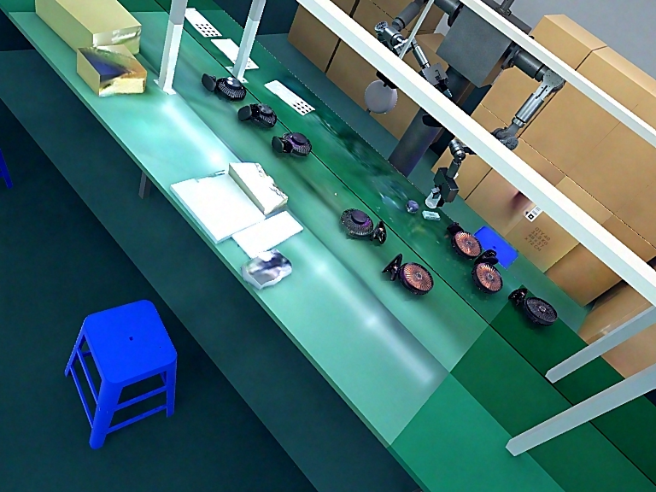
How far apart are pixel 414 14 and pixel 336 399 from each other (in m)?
1.94

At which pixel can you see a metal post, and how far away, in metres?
[175, 29], 1.957 metres

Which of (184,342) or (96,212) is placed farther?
(96,212)

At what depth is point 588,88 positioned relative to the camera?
169.8 centimetres

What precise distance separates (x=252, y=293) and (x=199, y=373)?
71.5 centimetres

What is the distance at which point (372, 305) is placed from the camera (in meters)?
1.81

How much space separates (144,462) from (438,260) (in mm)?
1496

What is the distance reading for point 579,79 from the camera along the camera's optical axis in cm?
170.6

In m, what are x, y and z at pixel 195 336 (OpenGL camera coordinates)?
(-0.638, -0.437, -2.236)

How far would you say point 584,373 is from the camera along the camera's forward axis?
2.06 metres

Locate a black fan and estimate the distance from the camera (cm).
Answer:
(248, 112), 217.3 cm

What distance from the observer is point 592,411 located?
137.5 cm

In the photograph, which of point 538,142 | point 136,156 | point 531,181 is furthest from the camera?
point 538,142

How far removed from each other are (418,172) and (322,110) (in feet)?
5.42

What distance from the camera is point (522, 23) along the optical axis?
2115 mm

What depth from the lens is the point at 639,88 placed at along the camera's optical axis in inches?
116.64

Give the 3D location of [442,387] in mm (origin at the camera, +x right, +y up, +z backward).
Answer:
(414, -514, -1691)

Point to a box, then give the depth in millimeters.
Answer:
(119, 73), 1937 millimeters

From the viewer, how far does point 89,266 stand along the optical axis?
2.25m

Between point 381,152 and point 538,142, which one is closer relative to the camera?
point 538,142

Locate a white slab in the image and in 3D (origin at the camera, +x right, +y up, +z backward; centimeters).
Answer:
(231, 211), at (-37.5, 13.4, -180.0)
